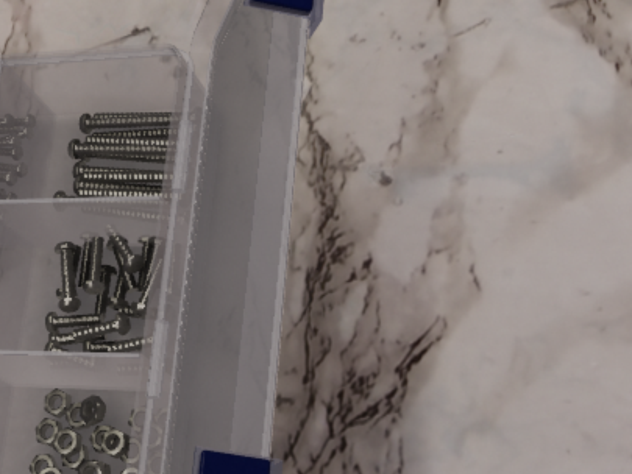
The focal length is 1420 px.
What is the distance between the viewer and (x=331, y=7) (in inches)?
18.56

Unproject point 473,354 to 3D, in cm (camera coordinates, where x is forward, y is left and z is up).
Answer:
(42.0, -4.5, -3.4)

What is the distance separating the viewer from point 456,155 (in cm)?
44.2

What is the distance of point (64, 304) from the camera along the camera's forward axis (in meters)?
0.444

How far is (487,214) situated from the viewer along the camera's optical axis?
0.433m

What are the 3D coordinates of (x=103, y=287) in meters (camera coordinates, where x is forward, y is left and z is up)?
(0.446, 0.067, -0.016)

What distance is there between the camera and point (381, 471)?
41.6 cm

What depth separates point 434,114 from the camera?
17.65 inches

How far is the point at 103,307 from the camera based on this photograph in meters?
0.452

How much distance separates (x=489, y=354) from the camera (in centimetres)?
41.8

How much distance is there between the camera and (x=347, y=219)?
445 mm
